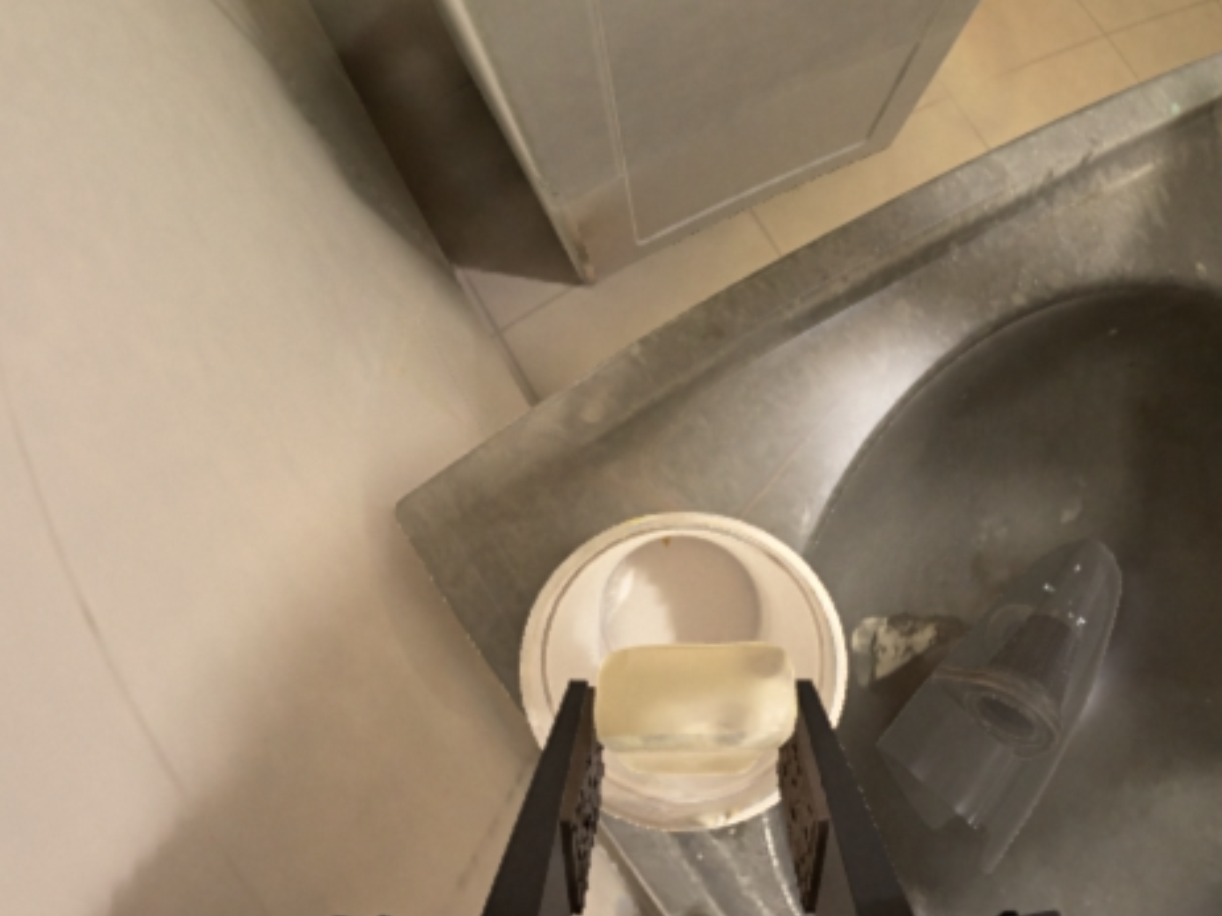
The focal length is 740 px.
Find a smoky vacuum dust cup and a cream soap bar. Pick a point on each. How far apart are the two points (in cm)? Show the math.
Smoky vacuum dust cup: pixel (959, 748), depth: about 44.0 cm
Cream soap bar: pixel (682, 732), depth: about 12.7 cm
Offset across the image: about 21.4 cm
Depth offset = 44.0 - 12.7 = 31.3 cm
Total distance = sqrt(offset across the image^2 + depth offset^2) = sqrt(21.4^2 + 31.3^2) = 37.9 cm
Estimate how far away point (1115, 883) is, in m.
0.465
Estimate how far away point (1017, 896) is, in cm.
47.2
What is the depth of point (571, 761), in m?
0.129
